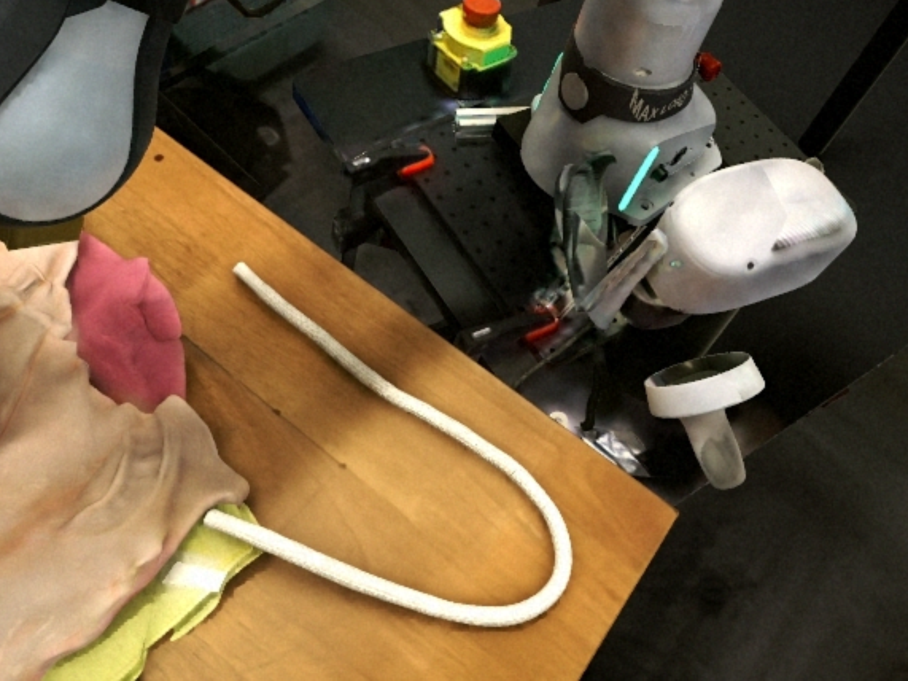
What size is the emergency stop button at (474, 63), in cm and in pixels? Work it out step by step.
True span ≈ 11.0 cm
Opposite edges: (450, 8), (489, 98)
Span in pixels = √((489 − 450)² + (98 − 8)²) = 98 px
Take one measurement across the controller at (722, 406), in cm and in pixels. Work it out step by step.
True span ≈ 7.8 cm
Opposite edges: (688, 436), (759, 375)
Span in pixels = √((759 − 688)² + (436 − 375)²) = 94 px
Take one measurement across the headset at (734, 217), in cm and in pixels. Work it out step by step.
True span ≈ 22.0 cm
Opposite edges: (564, 254), (841, 195)
Span in pixels = √((841 − 564)² + (254 − 195)²) = 283 px
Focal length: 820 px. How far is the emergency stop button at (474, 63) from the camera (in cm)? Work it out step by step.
Depth = focal length × true span / span in pixels = 820 × 11.0 / 98 = 92.0 cm
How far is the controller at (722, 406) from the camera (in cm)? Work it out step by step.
Depth = focal length × true span / span in pixels = 820 × 7.8 / 94 = 68.0 cm
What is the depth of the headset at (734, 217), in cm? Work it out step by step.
Depth = focal length × true span / span in pixels = 820 × 22.0 / 283 = 63.7 cm
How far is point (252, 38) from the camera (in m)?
2.178
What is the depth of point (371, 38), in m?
2.253
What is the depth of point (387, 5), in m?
2.345
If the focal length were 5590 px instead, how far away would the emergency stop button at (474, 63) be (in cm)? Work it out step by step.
Depth = focal length × true span / span in pixels = 5590 × 11.0 / 98 = 627.4 cm
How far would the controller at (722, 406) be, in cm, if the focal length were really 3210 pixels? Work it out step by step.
Depth = focal length × true span / span in pixels = 3210 × 7.8 / 94 = 266.4 cm
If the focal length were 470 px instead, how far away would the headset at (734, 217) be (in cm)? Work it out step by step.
Depth = focal length × true span / span in pixels = 470 × 22.0 / 283 = 36.5 cm
